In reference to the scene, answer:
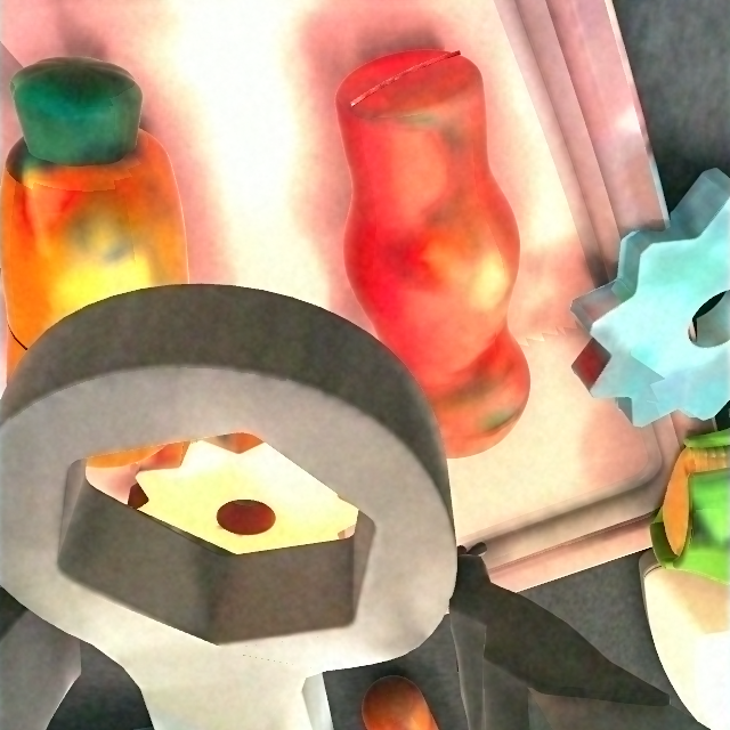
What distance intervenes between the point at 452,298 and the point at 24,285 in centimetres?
6.3

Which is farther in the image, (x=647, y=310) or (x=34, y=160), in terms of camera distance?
(x=647, y=310)

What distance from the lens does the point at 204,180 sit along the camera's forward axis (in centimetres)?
14.7

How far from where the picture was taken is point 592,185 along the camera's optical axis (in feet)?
0.470

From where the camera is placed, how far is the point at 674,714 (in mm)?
56

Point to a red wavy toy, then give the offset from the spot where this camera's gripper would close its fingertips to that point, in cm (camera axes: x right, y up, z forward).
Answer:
(432, 159), offset (2.0, 5.0, 3.0)

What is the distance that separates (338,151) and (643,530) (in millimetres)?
119

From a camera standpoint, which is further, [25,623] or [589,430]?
[589,430]

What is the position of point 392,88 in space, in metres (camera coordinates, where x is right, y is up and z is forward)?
(0.004, 0.038, 0.120)

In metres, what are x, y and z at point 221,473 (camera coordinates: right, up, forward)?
(-0.030, -0.023, 0.184)

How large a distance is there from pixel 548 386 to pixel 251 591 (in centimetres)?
11.1

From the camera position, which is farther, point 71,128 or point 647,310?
point 647,310

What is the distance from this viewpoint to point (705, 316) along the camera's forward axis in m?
0.168

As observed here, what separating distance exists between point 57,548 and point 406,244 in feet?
0.238

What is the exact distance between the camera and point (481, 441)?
0.502ft

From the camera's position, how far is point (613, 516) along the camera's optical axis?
206 mm

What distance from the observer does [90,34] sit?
0.423 feet

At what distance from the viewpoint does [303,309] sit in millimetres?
67
